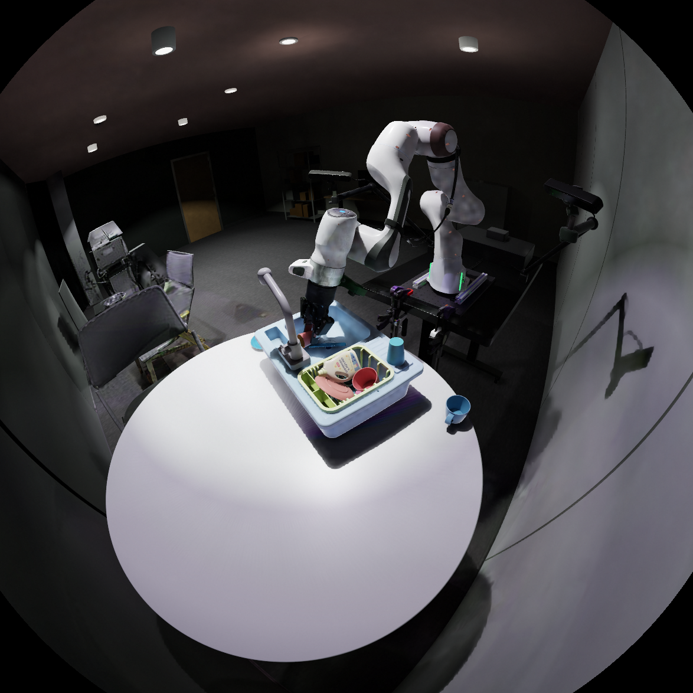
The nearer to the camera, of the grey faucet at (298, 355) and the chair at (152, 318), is the grey faucet.
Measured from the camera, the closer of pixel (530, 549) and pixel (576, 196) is pixel (576, 196).
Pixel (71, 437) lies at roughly 1.054m from the camera.
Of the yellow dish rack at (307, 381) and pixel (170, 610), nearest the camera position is pixel (170, 610).
